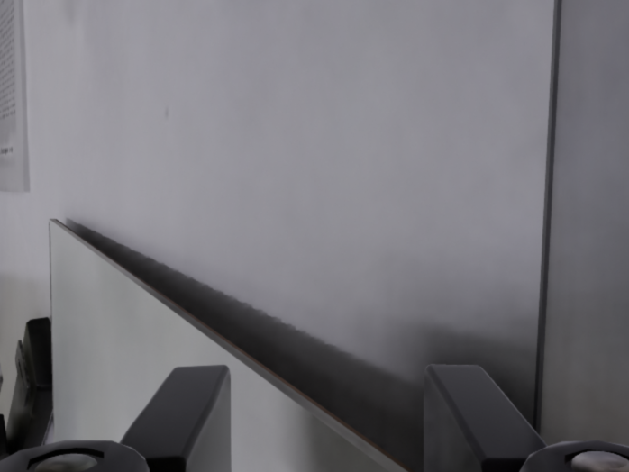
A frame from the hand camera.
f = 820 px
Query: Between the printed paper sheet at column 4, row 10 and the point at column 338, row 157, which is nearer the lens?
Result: the point at column 338, row 157
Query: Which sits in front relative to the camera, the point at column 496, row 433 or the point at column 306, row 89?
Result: the point at column 496, row 433
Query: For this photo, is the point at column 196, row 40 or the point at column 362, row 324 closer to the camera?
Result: the point at column 362, row 324
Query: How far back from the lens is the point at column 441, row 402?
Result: 92 mm
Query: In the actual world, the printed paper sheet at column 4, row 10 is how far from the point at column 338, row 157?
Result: 389 mm
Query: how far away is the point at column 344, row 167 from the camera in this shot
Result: 143 mm
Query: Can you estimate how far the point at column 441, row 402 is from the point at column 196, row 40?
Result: 138 mm
